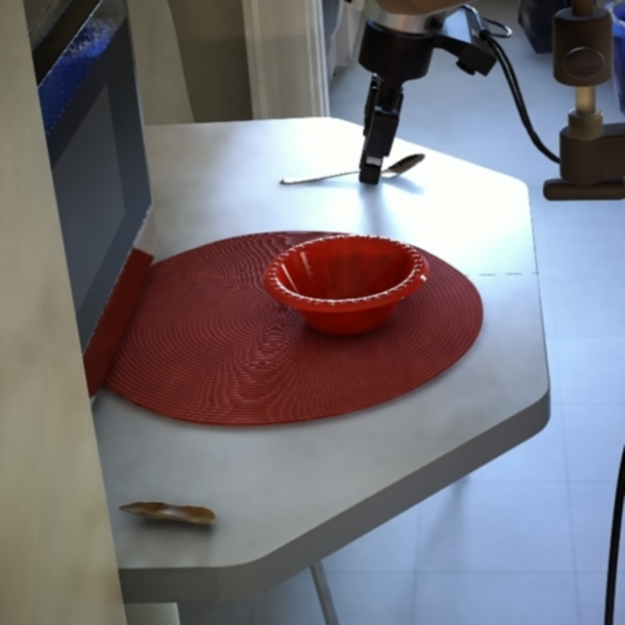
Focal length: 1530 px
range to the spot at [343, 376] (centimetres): 132
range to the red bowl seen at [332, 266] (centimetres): 144
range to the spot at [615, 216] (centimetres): 324
